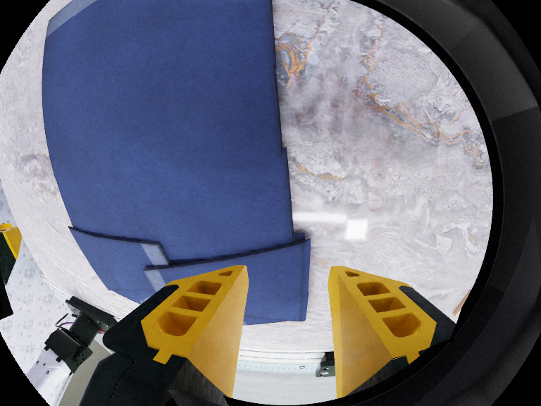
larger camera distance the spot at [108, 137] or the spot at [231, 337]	the spot at [108, 137]
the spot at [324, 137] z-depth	129 mm
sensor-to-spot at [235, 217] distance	156 mm
